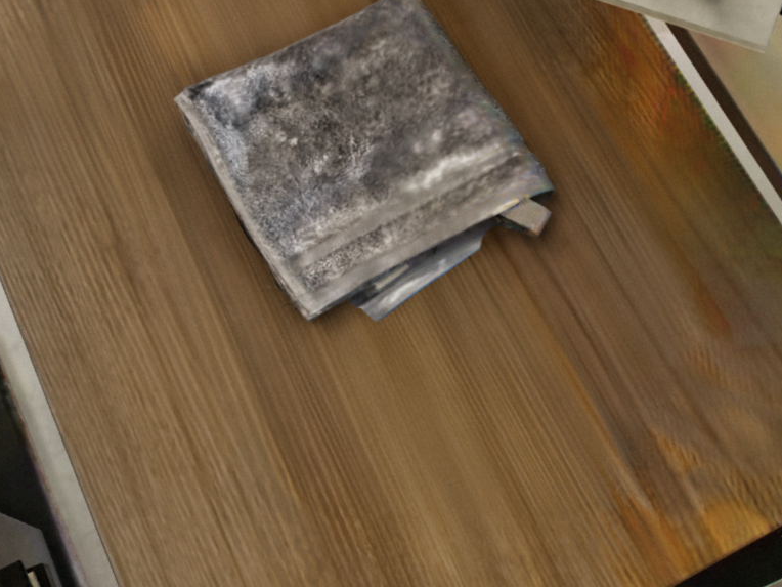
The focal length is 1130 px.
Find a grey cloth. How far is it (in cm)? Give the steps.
Location: (389, 149)
Endpoints: (240, 225), (490, 94)
Span in the image = sqrt((490 - 240)^2 + (225 - 94)^2) = 282 px
Real span ≈ 17.6 cm
Distance = focal length * real span / span in the image = 1130 * 17.6 / 282 = 70.5 cm
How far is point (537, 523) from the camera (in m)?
0.636
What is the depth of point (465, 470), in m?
0.645
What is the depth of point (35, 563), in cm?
115.8
